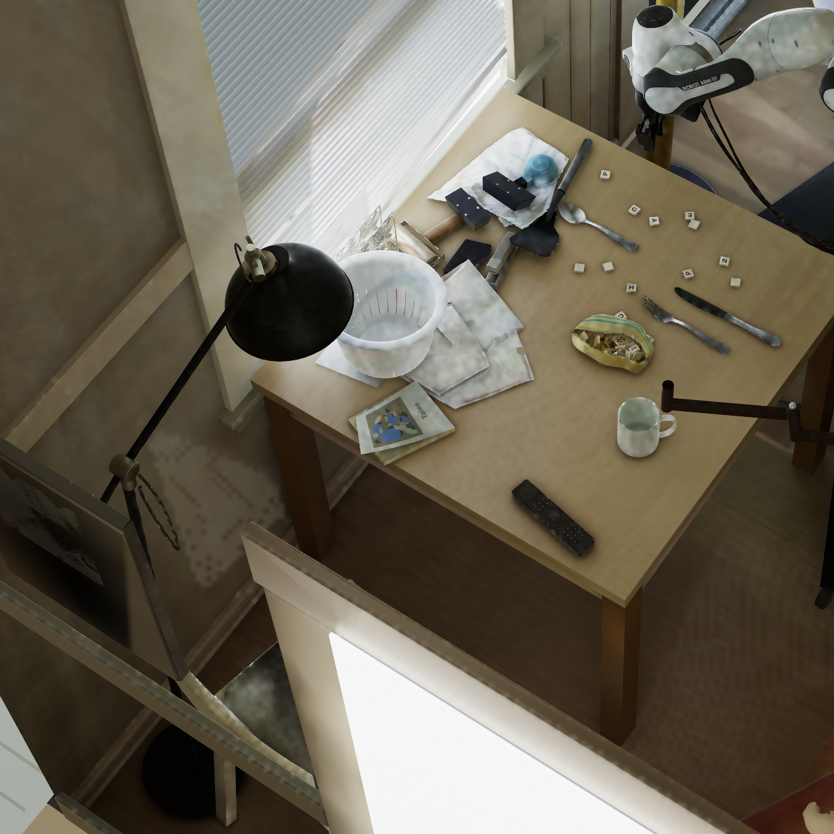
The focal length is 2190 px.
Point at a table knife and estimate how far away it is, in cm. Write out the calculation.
Location: (767, 337)
Edge pixels: (675, 291), (780, 344)
Apparent span = √((780 − 675)² + (344 − 291)²) = 118 px
Physical span ≈ 24.5 cm
Distance from the camera = focal length × physical span ÷ apparent span = 2190 × 24.5 ÷ 118 = 454.7 cm
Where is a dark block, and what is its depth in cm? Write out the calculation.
Location: (505, 188)
Edge pixels: (488, 174), (530, 202)
Apparent span = √((530 − 488)² + (202 − 174)²) = 50 px
Physical span ≈ 11.0 cm
Distance from the camera = focal length × physical span ÷ apparent span = 2190 × 11.0 ÷ 50 = 481.8 cm
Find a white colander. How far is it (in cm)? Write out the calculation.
Location: (393, 345)
Edge pixels: (392, 251), (392, 377)
Apparent span = 377 − 251 = 126 px
Physical span ≈ 25.3 cm
Distance from the camera = focal length × physical span ÷ apparent span = 2190 × 25.3 ÷ 126 = 439.7 cm
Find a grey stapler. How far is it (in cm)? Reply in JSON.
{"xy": [503, 255], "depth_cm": 449.7}
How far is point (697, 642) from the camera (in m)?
4.884
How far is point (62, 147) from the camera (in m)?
3.497
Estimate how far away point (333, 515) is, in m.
5.117
